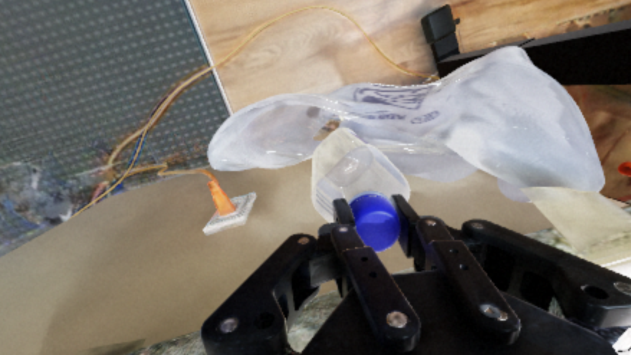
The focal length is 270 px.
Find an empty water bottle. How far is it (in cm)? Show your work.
Position in the image: (334, 174)
Edges: (312, 182), (389, 159)
Apparent size = √((389 - 312)² + (182 - 159)²) = 80 px
True size ≈ 5.8 cm
Distance = focal length · true size / apparent size = 270 · 5.8 / 80 = 19.6 cm
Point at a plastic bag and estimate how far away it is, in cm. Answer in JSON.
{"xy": [509, 114], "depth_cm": 24.1}
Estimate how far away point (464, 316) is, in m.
0.074
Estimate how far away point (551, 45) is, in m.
0.458
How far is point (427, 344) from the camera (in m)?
0.070
